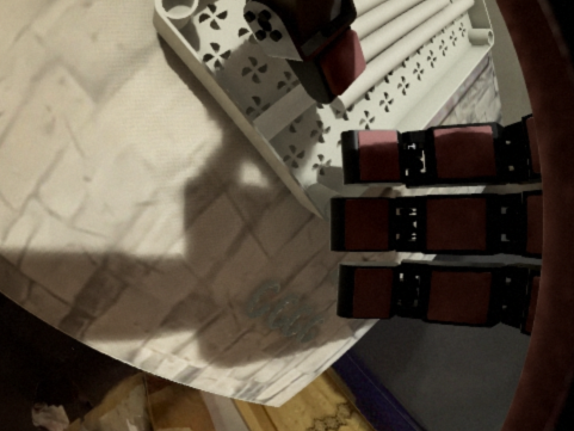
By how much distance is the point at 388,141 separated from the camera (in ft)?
0.398

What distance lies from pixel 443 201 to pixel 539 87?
117 millimetres

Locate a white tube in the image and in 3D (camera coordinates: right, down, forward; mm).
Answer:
(399, 28), at (75, -124, 148)

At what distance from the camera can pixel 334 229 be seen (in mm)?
133

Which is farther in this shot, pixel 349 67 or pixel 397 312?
pixel 397 312

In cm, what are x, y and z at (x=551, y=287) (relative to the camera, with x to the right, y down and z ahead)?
(1.6, 0.4, 1.1)

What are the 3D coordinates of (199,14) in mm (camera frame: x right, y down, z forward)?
(-42, -98, 108)

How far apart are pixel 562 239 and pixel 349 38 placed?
4.03 inches

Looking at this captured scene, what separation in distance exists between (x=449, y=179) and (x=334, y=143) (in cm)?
8.1

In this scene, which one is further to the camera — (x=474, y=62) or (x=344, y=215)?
(x=474, y=62)

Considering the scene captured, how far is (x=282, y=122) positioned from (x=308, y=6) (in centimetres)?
7.1

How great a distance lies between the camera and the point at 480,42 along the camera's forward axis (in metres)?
0.194

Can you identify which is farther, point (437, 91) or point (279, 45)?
point (437, 91)

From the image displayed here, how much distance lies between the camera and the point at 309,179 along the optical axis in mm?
177

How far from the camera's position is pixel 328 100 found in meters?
0.107

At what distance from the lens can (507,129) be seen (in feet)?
0.336

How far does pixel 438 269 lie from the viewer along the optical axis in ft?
0.377

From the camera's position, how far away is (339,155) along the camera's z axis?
0.181 metres
